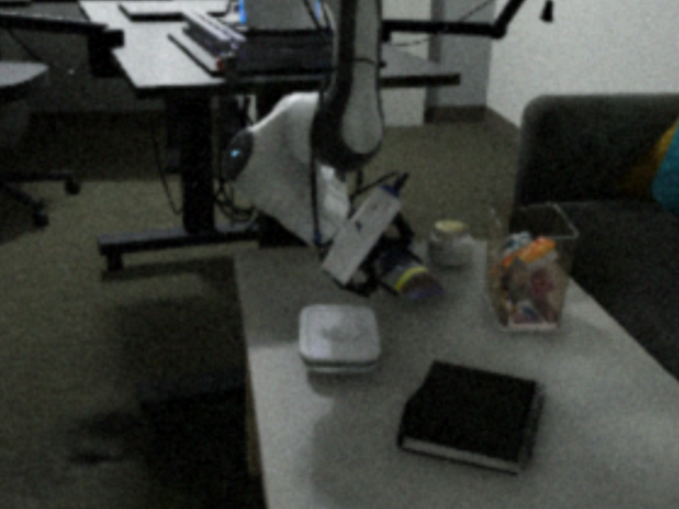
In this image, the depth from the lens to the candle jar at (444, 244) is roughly 1.46m.
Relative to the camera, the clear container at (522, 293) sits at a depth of 1.23m.
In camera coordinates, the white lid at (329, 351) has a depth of 1.11m.
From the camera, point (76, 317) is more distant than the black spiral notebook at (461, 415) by 1.26m.
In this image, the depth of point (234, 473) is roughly 1.64m.
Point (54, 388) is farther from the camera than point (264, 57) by 0.35m.
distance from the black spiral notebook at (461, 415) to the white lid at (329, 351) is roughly 0.20m
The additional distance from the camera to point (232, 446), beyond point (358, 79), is 0.65m.
